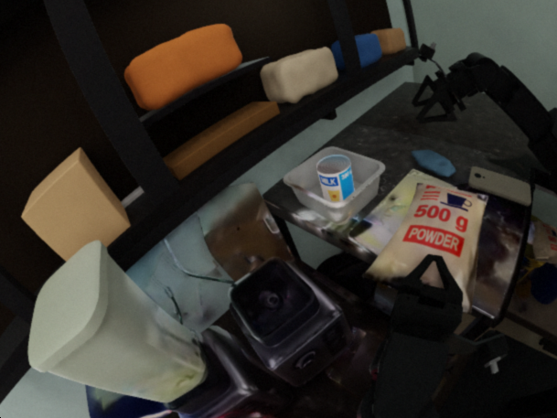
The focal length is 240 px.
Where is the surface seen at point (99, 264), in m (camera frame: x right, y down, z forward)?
(-0.182, 0.057, 0.193)

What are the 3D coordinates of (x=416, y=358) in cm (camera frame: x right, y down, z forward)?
(11.0, 12.0, 14.5)

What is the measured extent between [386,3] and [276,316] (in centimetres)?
123.0

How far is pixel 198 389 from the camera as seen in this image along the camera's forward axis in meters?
0.312

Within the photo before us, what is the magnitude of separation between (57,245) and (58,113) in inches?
8.48

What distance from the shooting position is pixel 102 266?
0.648 feet

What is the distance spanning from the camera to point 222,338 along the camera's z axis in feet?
1.319

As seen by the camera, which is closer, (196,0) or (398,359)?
(398,359)

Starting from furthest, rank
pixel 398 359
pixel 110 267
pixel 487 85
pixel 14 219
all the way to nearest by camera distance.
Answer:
pixel 487 85, pixel 14 219, pixel 110 267, pixel 398 359

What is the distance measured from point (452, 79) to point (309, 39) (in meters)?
0.393

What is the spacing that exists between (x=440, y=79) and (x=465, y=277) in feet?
1.210

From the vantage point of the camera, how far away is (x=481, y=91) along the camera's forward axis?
0.980 feet

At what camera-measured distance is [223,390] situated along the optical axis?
299 mm

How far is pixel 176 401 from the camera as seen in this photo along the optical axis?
0.966 ft

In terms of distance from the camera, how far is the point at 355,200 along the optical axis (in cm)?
43.8

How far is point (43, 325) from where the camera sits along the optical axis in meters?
0.144

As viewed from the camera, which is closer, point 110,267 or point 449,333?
point 449,333
